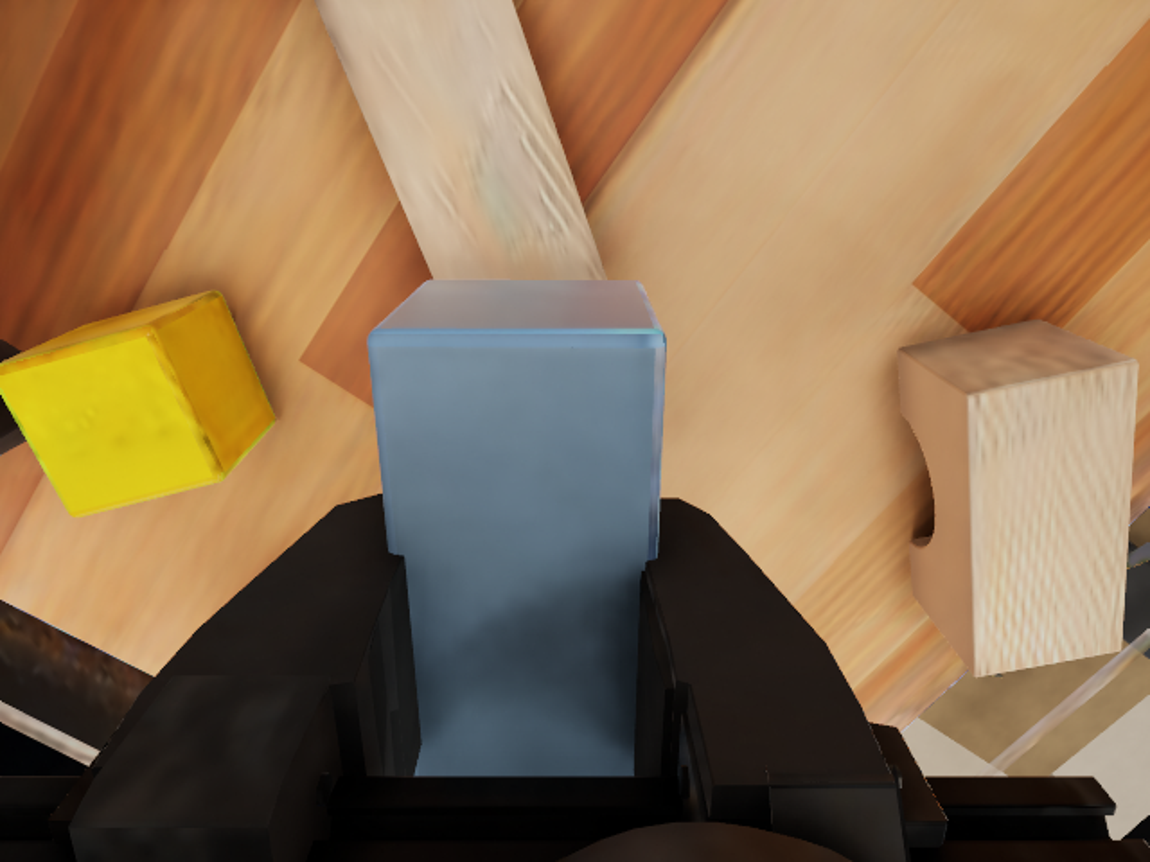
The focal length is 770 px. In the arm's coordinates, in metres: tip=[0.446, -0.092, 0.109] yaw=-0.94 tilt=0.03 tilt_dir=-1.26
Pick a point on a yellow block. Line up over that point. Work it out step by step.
Yellow block: pixel (175, 365)
Spot straight below the gripper: (540, 413)
Gap right in the picture ≈ -0.059 m
Gap up in the picture ≈ 0.019 m
Picture right, in the arm's axes = (cos(yaw), sin(yaw)) = (cos(-0.94), sin(-0.94)) = (0.590, -0.808)
Picture up, in the arm's axes = (-sin(yaw), cos(yaw)) = (0.808, 0.590)
Move = gap right × picture right + gap up × picture up = -0.059 × (0.590, -0.808) + 0.019 × (0.808, 0.590) = (-0.019, 0.059) m
New position = tip + move = (0.446, -0.092) + (-0.019, 0.059) = (0.427, -0.033) m
Distance to move = √((-0.019)² + 0.059²) = 0.062 m
Lined up before the move (within 0.02 m)? 0.062 ≥ 0.02, so no
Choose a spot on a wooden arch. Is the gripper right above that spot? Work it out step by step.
Wooden arch: pixel (987, 430)
Spot straight below the gripper: (540, 413)
Gap right in the picture ≈ 0.078 m
Gap up in the picture ≈ 0.008 m (as if seen from straight overhead; perspective puts the point's pixel below the landing spot)
Picture right, in the arm's axes = (cos(yaw), sin(yaw)) = (cos(-0.94), sin(-0.94)) = (0.590, -0.808)
Picture up, in the arm's axes = (-sin(yaw), cos(yaw)) = (0.808, 0.590)
Move = gap right × picture right + gap up × picture up = 0.078 × (0.590, -0.808) + 0.008 × (0.808, 0.590) = (0.052, -0.058) m
New position = tip + move = (0.446, -0.092) + (0.052, -0.058) = (0.498, -0.150) m
Distance to move = √(0.052² + (-0.058)²) = 0.078 m
Lined up (within 0.02 m)? 0.078 ≥ 0.02, so no
